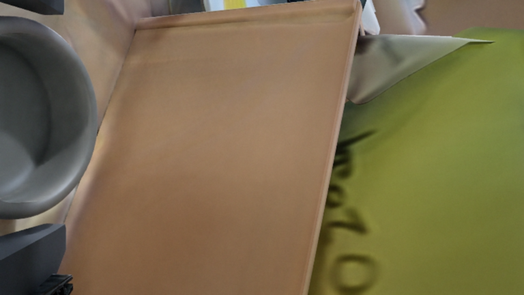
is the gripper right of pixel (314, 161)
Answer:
No
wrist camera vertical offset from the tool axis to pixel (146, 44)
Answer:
3.7 centimetres up
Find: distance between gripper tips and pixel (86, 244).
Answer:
5.2 centimetres
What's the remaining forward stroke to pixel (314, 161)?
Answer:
0.6 centimetres
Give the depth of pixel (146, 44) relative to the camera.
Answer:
25.2 centimetres
